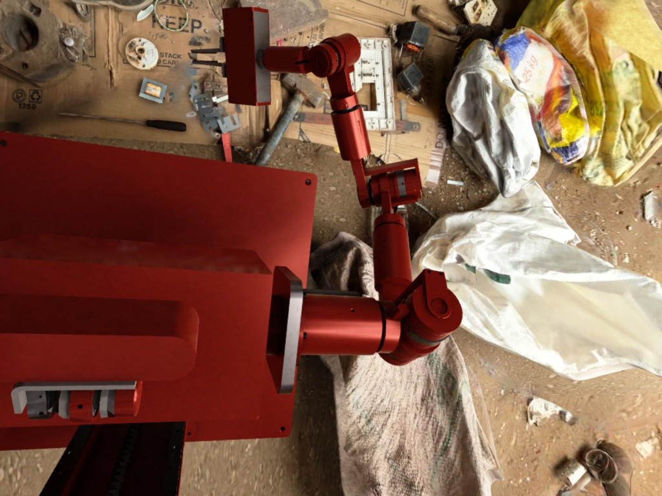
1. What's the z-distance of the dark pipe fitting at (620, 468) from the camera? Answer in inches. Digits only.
60
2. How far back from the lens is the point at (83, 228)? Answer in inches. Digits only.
30
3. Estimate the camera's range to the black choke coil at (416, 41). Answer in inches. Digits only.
43
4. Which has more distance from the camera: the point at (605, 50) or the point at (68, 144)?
point at (605, 50)
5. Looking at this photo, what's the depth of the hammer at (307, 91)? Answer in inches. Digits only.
41
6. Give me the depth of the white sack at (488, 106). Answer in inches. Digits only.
41
